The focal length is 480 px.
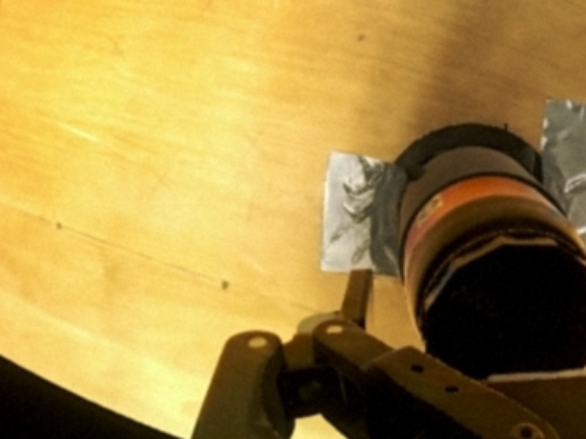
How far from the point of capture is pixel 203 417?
85 mm

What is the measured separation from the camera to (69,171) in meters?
0.31

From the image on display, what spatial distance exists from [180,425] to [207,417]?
0.985 feet

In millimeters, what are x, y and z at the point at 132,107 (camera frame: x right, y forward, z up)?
(-103, 283, 69)

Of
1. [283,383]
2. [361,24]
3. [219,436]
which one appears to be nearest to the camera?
[219,436]

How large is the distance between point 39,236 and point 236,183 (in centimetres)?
17.0

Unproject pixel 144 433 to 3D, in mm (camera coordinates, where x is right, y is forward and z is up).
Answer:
(-238, 648, -311)

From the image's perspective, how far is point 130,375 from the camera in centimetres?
34.4

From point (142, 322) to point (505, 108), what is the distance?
10.80 inches

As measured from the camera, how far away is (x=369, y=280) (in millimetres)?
141

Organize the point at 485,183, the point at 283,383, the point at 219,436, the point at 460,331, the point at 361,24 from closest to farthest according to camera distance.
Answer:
the point at 219,436 < the point at 283,383 < the point at 460,331 < the point at 485,183 < the point at 361,24

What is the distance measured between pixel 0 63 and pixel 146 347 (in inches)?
9.24

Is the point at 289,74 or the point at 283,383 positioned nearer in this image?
the point at 283,383

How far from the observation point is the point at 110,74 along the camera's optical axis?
0.28 meters

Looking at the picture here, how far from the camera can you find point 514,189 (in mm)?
159

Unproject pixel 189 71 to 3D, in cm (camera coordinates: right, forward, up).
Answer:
(-6.3, 26.8, 8.6)

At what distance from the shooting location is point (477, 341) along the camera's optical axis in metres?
0.14

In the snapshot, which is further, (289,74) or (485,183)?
(289,74)

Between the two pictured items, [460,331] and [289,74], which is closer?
[460,331]

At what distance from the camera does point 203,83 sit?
0.27 m

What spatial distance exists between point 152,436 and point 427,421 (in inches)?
27.01

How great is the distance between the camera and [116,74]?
280 millimetres
